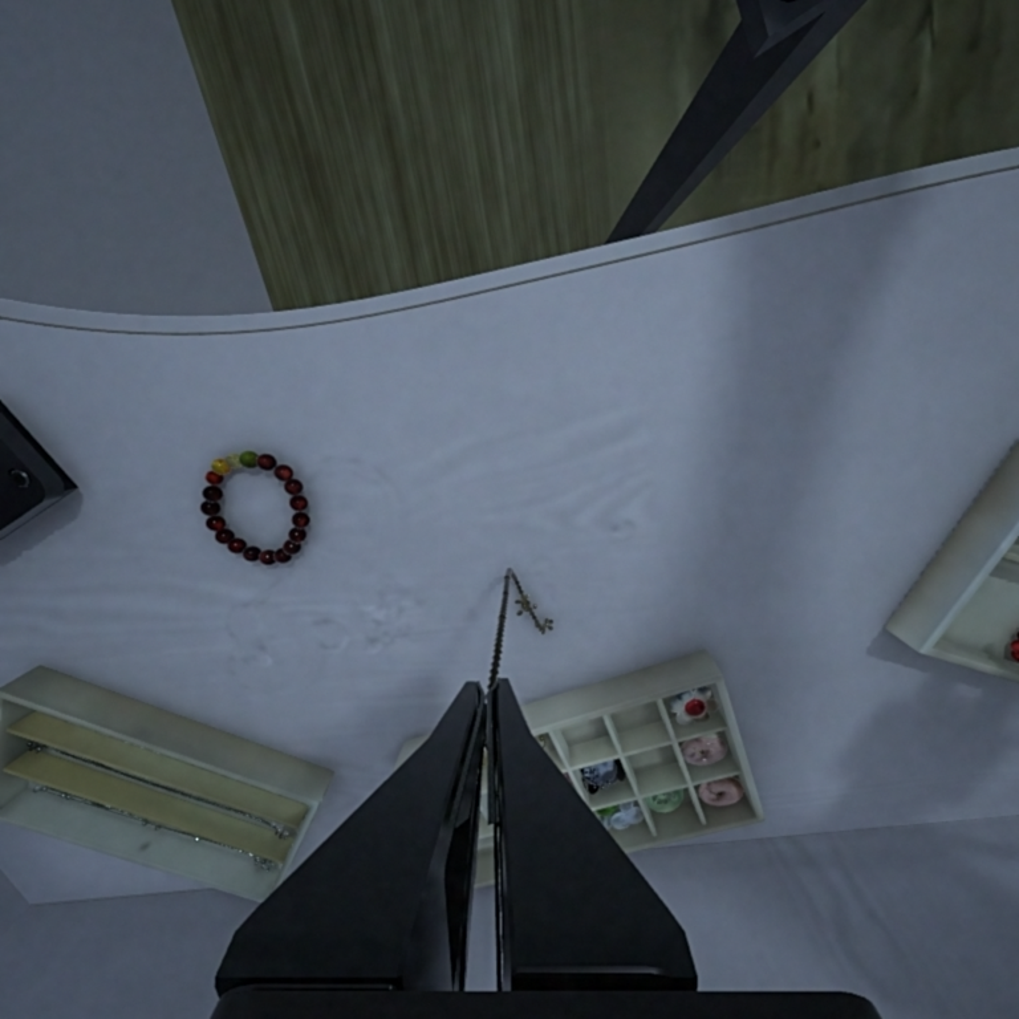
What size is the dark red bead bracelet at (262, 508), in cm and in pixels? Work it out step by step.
Physical size ~ 6.0 cm
Edges: (205, 500), (309, 515)
Size in pixels = sqrt((309 - 205)**2 + (515 - 500)**2) = 105 px
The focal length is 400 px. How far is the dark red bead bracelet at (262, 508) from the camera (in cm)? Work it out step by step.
Depth = focal length * physical size / size in pixels = 400 * 6.0 / 105 = 22.9 cm
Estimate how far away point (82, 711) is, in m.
0.28
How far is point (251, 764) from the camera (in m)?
0.29
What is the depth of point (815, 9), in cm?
16.5
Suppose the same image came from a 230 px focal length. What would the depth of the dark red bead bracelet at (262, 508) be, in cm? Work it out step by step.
Depth = focal length * physical size / size in pixels = 230 * 6.0 / 105 = 13.1 cm
